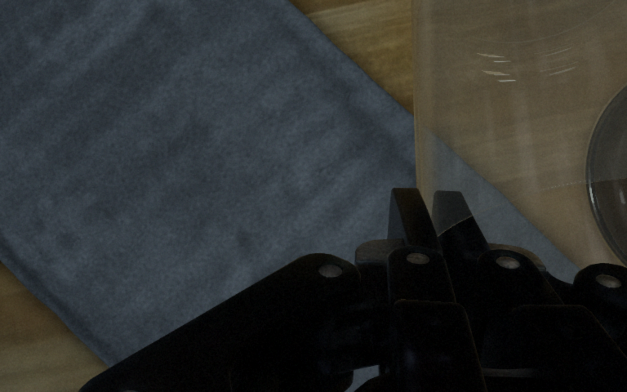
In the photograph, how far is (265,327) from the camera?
0.101 m

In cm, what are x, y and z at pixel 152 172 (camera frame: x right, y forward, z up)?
(-8.0, 30.4, 1.2)

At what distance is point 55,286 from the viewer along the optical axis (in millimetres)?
297

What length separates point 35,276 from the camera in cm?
29.8

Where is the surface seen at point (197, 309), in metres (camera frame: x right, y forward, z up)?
(-0.056, 0.296, -0.055)

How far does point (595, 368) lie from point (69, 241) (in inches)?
10.44

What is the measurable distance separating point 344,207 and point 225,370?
21.3 centimetres

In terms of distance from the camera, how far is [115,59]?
31.0cm

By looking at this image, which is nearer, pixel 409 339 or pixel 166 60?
pixel 409 339

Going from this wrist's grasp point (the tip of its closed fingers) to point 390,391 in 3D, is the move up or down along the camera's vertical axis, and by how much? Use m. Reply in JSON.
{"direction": "down", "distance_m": 0.022}

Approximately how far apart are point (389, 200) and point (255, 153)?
7.0cm

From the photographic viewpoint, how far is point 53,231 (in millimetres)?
300

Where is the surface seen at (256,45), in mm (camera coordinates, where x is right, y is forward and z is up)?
(-29, 310, 76)

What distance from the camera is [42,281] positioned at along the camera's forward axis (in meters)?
0.298

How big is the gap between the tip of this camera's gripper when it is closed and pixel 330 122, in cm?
14.4

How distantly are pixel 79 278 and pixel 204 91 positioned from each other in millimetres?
110

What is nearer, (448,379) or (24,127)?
(448,379)

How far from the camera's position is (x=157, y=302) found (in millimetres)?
297

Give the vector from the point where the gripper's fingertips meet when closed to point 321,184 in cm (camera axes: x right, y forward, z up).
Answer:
(-2.7, 13.3, 1.2)

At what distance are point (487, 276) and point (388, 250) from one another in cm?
2.6

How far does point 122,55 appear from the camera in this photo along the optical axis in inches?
12.21

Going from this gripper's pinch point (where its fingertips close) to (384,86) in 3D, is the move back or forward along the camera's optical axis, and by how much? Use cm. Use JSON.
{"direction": "forward", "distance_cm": 14.5}

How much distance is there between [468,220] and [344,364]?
49 mm

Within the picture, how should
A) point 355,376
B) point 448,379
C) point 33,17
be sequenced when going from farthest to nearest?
point 33,17 > point 355,376 > point 448,379

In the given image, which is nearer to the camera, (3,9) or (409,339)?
(409,339)

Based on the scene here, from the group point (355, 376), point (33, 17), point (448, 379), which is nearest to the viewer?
point (448, 379)

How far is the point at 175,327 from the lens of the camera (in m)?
0.295
